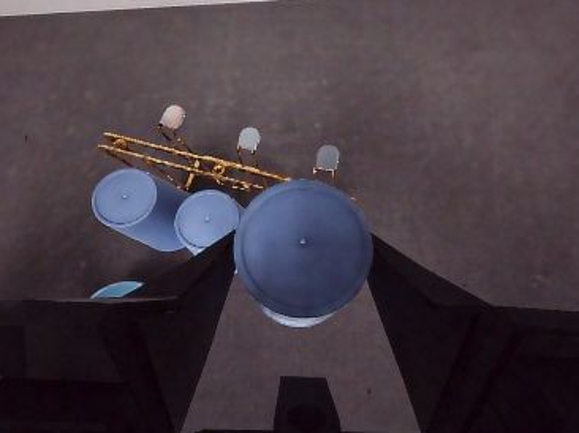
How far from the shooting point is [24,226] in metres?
0.370

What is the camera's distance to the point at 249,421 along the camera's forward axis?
316mm

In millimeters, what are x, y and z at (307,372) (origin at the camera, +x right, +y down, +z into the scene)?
(23, 192, 323)

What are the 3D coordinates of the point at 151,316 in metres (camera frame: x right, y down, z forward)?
(-0.033, 0.023, 0.059)

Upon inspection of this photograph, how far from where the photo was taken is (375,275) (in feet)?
0.345

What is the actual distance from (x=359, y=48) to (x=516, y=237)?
39.3cm

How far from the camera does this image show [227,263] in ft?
0.351

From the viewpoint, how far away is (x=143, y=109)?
40.3cm

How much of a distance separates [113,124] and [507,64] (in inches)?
27.04

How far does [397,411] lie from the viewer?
1.029 feet

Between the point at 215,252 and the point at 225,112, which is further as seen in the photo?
the point at 225,112

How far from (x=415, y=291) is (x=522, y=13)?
2.142ft

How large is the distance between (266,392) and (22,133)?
57.0cm

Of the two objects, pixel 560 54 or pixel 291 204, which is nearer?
pixel 291 204

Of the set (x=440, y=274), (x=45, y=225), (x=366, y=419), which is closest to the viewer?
(x=366, y=419)

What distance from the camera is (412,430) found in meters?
0.310

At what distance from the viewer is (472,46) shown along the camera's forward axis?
1.332 feet
